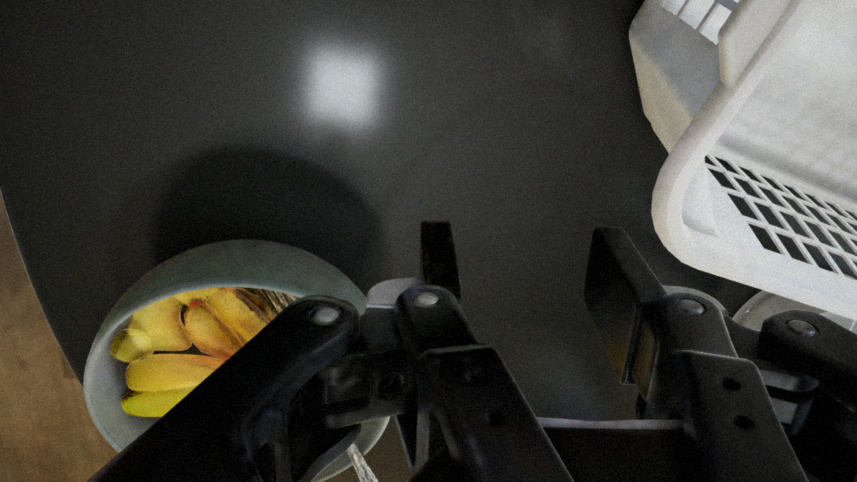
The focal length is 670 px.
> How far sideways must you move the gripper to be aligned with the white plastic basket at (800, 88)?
right: 0.161 m
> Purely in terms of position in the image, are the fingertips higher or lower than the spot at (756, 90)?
lower
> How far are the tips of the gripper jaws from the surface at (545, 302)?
0.223 m
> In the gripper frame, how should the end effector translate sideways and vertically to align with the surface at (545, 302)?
right: 0.048 m, then down: 0.121 m
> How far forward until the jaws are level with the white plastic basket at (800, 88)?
0.170 m
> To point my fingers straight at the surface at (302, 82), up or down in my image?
up
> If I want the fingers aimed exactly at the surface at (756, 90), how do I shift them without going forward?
right: 0.139 m, then up: 0.005 m
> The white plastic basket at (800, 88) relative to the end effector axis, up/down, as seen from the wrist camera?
up: 0.005 m
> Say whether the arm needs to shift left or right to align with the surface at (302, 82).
left
